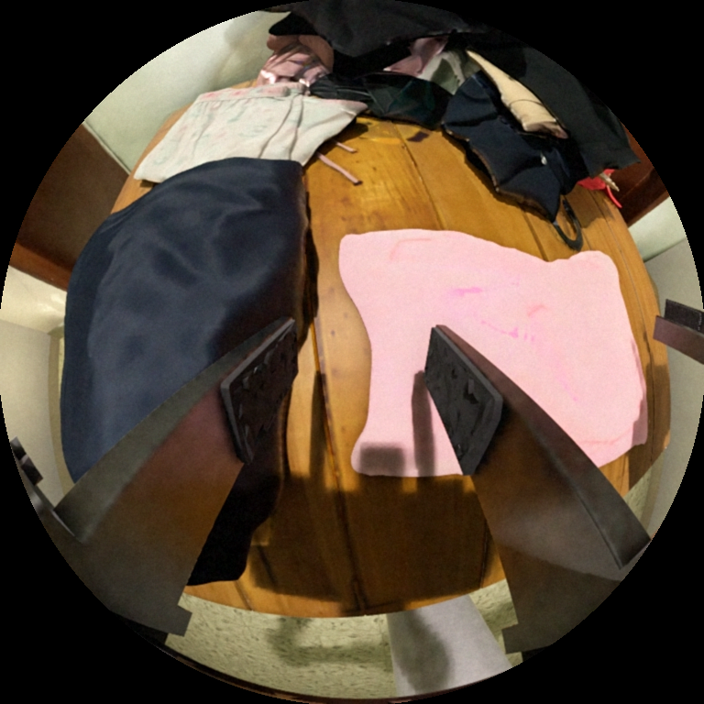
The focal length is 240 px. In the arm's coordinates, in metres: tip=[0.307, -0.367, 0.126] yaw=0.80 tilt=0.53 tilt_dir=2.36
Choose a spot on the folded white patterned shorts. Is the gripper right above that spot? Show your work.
Folded white patterned shorts: pixel (284, 112)
Spot straight below the gripper: (360, 364)
Offset right in the image: about -0.087 m
Offset up in the image: about 0.247 m
Image right, in the arm's axes = (cos(yaw), sin(yaw)) = (cos(0.80), sin(0.80)) = (0.697, 0.717)
Image up, in the arm's axes = (-sin(yaw), cos(yaw)) = (-0.717, 0.697)
Move = offset right * image right + offset up * image up = -0.087 * (0.697, 0.717) + 0.247 * (-0.717, 0.697) = (-0.238, 0.110) m
Target = tip + move = (0.307, -0.367) + (-0.238, 0.110) = (0.069, -0.257) m
Length of the move = sqrt((-0.238)^2 + 0.110^2) = 0.262 m
Lined up (within 0.02 m)? 0.262 >= 0.02, so no
